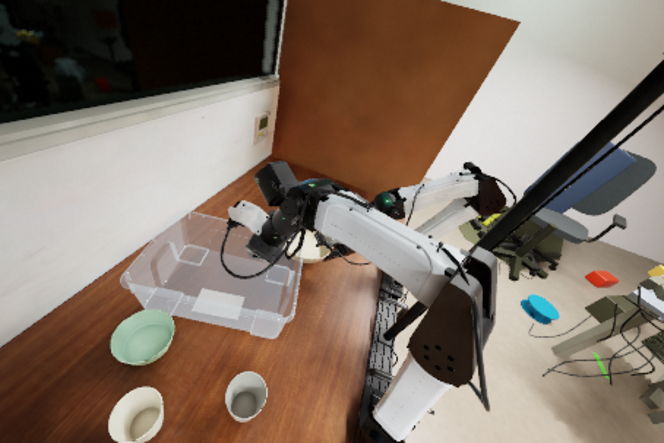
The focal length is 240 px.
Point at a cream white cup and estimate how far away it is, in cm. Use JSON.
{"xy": [138, 417], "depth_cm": 46.5}
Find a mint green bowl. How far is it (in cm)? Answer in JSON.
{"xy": [149, 345], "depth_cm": 55.7}
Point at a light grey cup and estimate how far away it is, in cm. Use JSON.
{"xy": [242, 408], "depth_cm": 50.9}
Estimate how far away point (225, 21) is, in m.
0.773
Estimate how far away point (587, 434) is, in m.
1.353
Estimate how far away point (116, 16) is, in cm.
50.0
